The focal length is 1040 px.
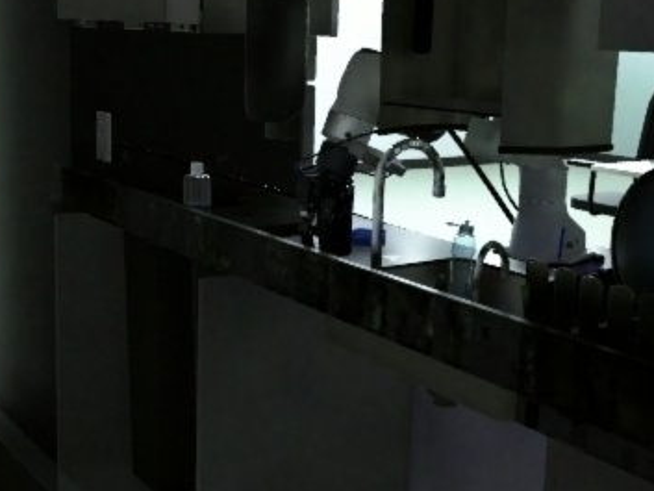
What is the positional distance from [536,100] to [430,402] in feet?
4.049

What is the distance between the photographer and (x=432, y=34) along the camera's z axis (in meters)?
1.681

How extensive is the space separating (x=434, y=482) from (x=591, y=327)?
123.8 centimetres

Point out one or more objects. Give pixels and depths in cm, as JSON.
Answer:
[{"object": "bottle", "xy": [460, 265], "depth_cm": 207.9}, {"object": "faucet spout", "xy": [440, 178], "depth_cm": 180.6}]

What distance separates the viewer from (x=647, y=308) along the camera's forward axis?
1.284 m

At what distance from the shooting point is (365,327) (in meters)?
1.705

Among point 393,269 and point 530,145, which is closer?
point 530,145

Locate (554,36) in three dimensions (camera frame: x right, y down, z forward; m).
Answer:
(0.303, -0.278, 1.377)

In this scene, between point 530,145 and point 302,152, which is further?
point 302,152

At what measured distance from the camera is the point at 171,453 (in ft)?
9.030

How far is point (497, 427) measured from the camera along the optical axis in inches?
90.93

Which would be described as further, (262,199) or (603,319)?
(262,199)

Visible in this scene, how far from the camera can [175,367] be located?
270.0 centimetres

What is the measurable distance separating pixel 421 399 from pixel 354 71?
0.962 meters

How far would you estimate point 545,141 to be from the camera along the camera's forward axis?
4.613ft

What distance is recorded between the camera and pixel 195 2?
2673mm

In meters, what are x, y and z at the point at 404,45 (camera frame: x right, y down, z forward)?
(0.124, -0.320, 1.652)

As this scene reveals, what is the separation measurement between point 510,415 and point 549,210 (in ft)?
2.880
